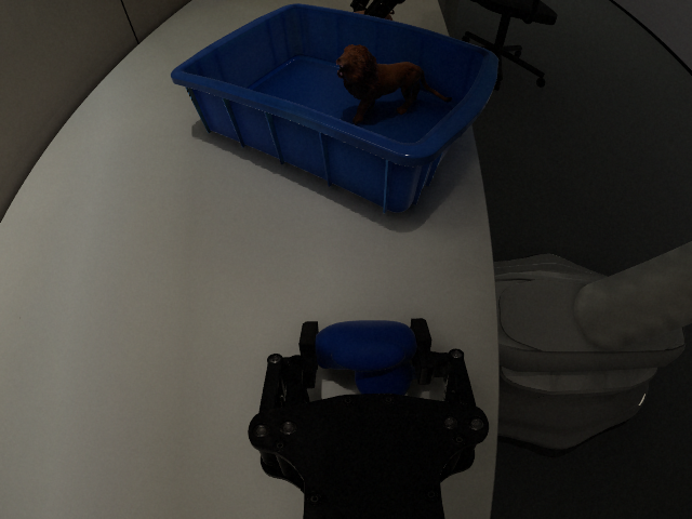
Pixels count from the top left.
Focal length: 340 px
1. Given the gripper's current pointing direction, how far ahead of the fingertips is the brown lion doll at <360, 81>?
15.1 cm
